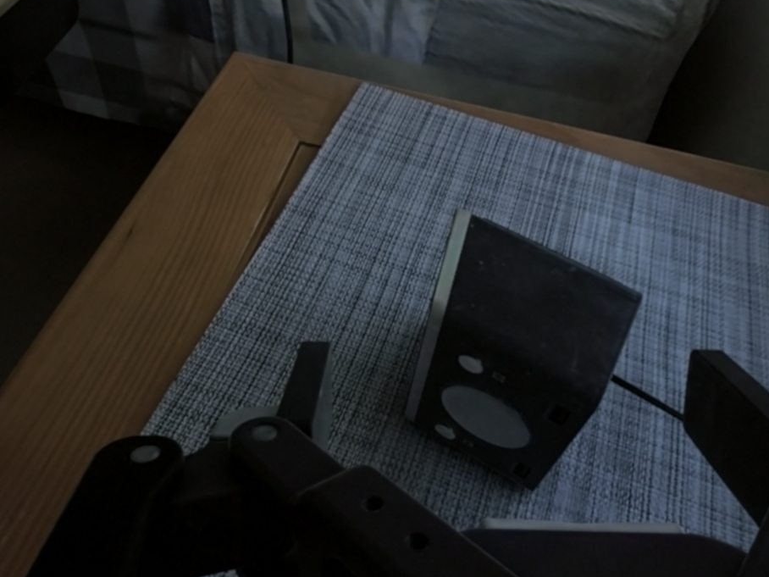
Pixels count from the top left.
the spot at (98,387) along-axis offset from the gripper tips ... 128 mm.
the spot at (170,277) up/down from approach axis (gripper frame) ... Down: 41 mm.
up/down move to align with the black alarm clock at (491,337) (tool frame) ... Down: 24 mm.
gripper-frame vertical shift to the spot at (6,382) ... Down: 76 mm.
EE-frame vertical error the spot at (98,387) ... Down: 79 mm.
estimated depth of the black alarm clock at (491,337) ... 240 mm.
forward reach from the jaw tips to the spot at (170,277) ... 183 mm.
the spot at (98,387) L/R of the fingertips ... Left.
